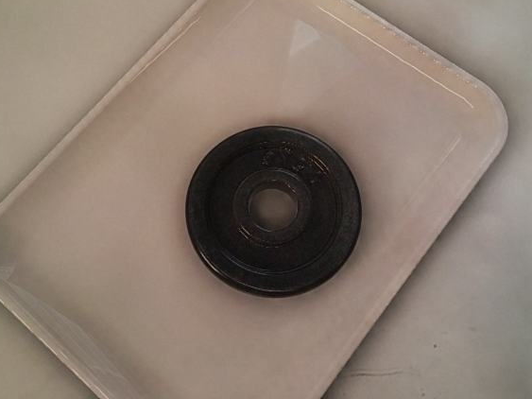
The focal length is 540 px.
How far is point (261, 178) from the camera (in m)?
0.292
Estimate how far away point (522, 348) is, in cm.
27.7
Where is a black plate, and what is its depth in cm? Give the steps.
Location: (273, 153)
Edge pixels: (185, 212), (361, 212)
Size in the image = 361 − 185 = 176 px
Real size ≈ 9.3 cm
Depth = focal length × real size / size in the image = 540 × 9.3 / 176 = 28.5 cm
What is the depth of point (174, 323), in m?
0.285
